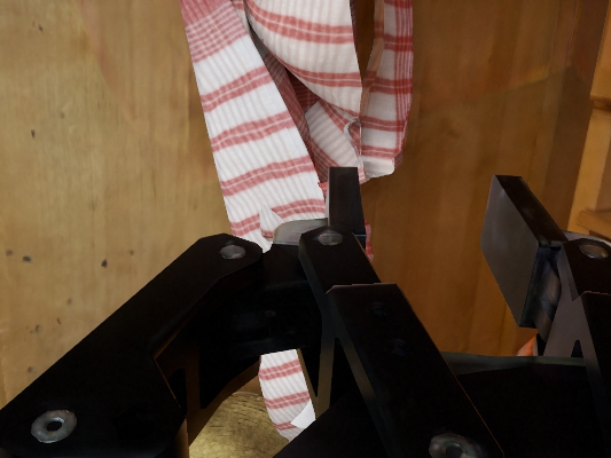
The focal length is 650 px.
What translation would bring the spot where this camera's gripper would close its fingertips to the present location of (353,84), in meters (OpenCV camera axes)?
(-0.002, -0.078, 0.204)

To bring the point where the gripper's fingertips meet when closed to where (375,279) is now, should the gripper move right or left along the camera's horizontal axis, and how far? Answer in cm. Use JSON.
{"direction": "left", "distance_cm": 1.8}

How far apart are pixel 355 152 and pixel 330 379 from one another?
0.31 meters

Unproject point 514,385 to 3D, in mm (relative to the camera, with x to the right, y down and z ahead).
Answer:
(30, 23, 94)

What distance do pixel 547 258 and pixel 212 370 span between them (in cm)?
7.1

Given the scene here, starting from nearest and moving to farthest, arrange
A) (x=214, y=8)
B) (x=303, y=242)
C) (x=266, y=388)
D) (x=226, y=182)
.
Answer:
(x=303, y=242) < (x=214, y=8) < (x=226, y=182) < (x=266, y=388)

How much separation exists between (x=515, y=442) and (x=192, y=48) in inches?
13.27

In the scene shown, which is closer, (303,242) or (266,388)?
(303,242)

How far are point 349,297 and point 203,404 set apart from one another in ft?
0.12

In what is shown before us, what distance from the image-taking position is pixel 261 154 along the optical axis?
0.40m

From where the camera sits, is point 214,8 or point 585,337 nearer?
point 585,337

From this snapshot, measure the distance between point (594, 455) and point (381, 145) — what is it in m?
0.34

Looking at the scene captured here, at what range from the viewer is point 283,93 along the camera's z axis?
1.330 feet

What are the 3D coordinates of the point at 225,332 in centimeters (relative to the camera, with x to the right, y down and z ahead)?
(-1.5, 2.0, 12.2)

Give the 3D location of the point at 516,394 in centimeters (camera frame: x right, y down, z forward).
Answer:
(3.0, 2.4, 9.2)

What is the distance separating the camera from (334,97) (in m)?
0.38

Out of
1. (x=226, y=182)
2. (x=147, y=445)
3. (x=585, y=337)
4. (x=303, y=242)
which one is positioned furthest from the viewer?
(x=226, y=182)

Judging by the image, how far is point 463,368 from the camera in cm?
9.7

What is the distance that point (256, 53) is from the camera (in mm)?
364

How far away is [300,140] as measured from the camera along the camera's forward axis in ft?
1.25

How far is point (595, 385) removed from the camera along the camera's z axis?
0.291 ft

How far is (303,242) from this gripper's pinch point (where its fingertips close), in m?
0.06

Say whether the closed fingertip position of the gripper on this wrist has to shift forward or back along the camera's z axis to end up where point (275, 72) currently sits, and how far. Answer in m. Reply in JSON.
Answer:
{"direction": "forward", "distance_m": 0.231}

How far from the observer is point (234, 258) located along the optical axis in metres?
0.12

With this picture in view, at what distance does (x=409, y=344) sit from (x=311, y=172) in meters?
0.30

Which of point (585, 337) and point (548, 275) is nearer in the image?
point (585, 337)

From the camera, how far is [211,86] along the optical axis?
0.38 metres
